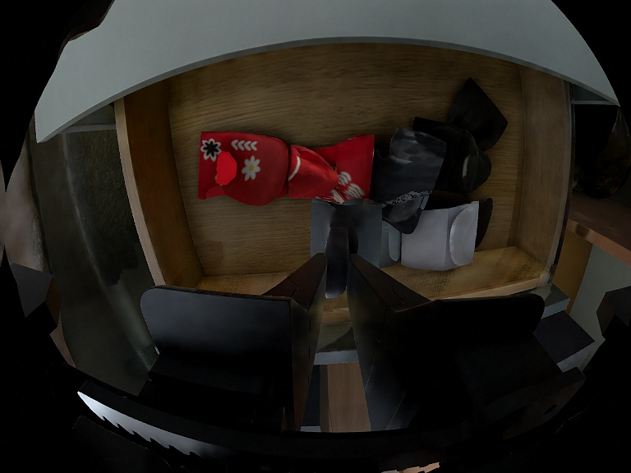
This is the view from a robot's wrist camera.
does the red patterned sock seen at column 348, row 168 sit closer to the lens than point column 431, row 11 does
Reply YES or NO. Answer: NO.
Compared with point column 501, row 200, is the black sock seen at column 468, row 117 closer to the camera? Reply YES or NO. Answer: YES.
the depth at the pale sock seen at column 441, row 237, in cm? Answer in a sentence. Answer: The distance from the camera to the pale sock seen at column 441, row 237 is 20.6 cm.
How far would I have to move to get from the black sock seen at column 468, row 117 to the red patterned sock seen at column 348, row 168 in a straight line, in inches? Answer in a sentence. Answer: The segment joining the black sock seen at column 468, row 117 and the red patterned sock seen at column 348, row 168 has a length of 4.8 in.
